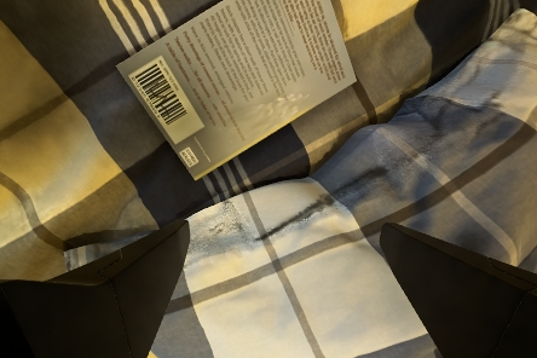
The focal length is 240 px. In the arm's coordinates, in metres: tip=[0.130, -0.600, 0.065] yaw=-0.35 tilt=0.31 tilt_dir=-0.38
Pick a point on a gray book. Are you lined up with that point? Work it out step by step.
Gray book: at (207, 63)
Going straight down, the gripper lands at: (223, 158)
Error right in the image ≈ -0.012 m
Error up in the image ≈ 0.081 m
Image right, in the arm's axes = (cos(yaw), sin(yaw)) = (cos(-0.35), sin(-0.35)) = (0.939, -0.343)
Image up, in the arm's axes = (-sin(yaw), cos(yaw)) = (0.343, 0.939)
Move = error right × image right + error up × image up = -0.012 × (0.939, -0.343) + 0.081 × (0.343, 0.939) = (0.017, 0.080) m
Target = tip + move = (0.130, -0.600) + (0.017, 0.080) = (0.147, -0.520) m
Length of the move = √(0.017² + 0.080²) = 0.082 m
Lined up (within 0.02 m)? 0.082 ≥ 0.02, so no
